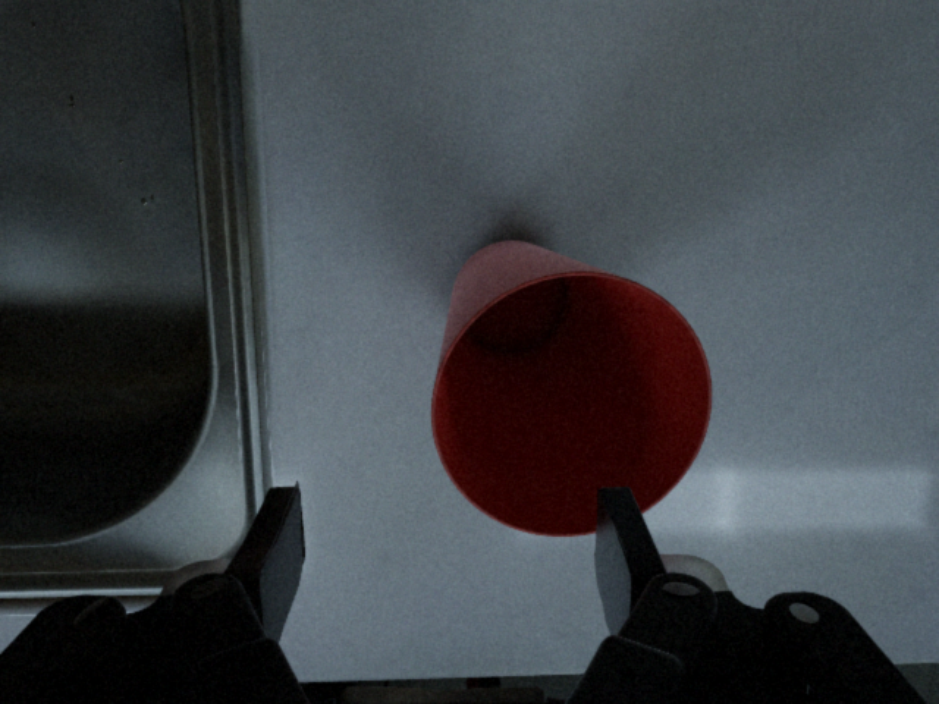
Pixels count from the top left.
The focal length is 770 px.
- Determine whether the gripper is lined up with the red cup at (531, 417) to a tolerance of 3.3 centimeters. (Y/N)
- N
- to reach the surface at (867, 47) the gripper should move how much each direction in its frame
Measure in cm.
- 19.4 centimeters to the right, then 11.6 centimeters up, then 22.9 centimeters forward
- Would you say the surface at (561, 437) is less than 17 centimeters from the gripper's fingertips? (Y/N)
- Y
